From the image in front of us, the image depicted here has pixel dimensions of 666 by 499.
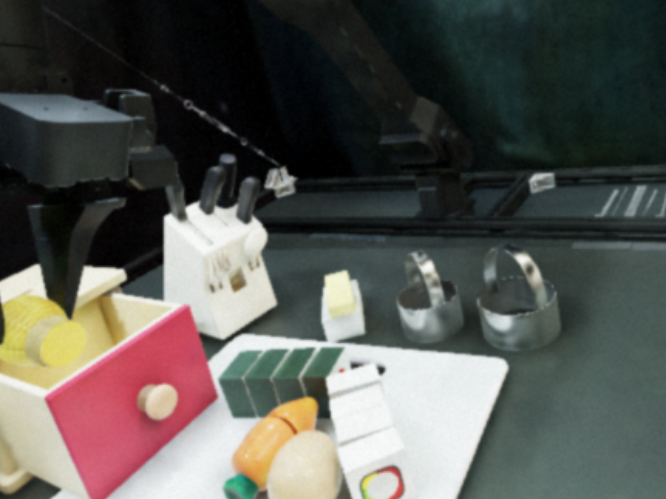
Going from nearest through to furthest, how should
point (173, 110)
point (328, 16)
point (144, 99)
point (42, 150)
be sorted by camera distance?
1. point (42, 150)
2. point (144, 99)
3. point (328, 16)
4. point (173, 110)

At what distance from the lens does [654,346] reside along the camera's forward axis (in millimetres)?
407

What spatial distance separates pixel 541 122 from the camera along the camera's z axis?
81.8 cm

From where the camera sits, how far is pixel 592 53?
688mm

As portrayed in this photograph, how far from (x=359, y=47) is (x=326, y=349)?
0.291 m

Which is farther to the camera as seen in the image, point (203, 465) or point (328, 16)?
point (328, 16)

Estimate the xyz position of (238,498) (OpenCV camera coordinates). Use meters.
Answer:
(-0.055, 0.148, 0.364)

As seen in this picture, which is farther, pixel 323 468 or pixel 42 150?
pixel 323 468

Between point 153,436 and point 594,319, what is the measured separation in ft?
1.164

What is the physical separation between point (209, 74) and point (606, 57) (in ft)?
2.040

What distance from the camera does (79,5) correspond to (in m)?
0.770

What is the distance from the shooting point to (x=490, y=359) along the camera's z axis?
0.435 meters

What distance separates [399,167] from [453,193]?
0.076 meters

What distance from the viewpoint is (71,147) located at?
0.270 m

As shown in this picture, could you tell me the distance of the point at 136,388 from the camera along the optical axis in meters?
0.426

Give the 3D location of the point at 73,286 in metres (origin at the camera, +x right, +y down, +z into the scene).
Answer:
(-0.151, 0.020, 0.353)

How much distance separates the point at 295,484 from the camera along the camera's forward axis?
1.061 ft

